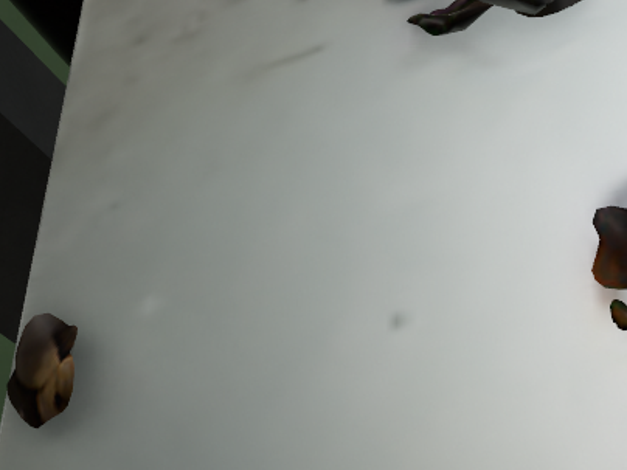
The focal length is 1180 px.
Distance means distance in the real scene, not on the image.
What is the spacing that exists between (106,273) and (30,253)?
1.750ft

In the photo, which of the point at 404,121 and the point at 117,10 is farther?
the point at 117,10

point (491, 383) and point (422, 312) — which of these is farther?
point (422, 312)

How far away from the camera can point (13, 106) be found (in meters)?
0.826

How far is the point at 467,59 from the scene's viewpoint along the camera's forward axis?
36.8 cm

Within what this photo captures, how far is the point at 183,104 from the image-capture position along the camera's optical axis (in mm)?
414

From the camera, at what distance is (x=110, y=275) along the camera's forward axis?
38.7 centimetres

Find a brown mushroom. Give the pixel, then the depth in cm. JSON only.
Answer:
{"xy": [39, 345], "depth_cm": 37.1}

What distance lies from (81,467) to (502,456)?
5.10 inches

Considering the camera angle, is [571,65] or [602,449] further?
[571,65]

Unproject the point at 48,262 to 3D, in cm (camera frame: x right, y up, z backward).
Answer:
(-9.0, -0.9, -40.2)

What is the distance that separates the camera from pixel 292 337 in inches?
13.52

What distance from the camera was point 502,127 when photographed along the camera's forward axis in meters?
0.349

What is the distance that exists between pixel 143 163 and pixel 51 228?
0.039m

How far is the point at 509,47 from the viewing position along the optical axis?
36.4 cm

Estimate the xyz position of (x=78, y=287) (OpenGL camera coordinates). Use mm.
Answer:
(-77, -17, -390)

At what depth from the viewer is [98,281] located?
388 millimetres

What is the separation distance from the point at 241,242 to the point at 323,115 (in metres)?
0.050
